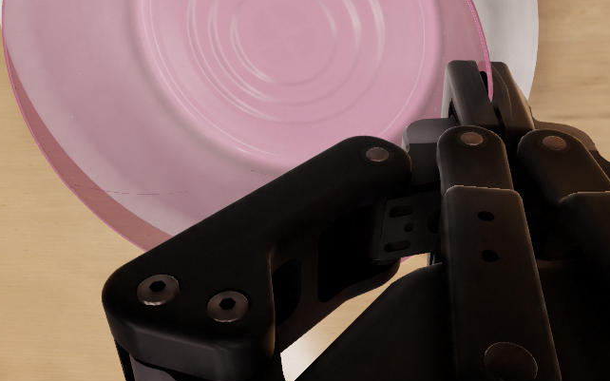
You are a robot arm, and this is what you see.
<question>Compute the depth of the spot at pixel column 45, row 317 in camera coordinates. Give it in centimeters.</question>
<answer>30.8 centimetres</answer>
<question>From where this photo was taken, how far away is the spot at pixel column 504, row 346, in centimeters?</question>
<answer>7.4 centimetres</answer>
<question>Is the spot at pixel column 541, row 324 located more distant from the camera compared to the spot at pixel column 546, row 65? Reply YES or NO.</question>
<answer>NO</answer>
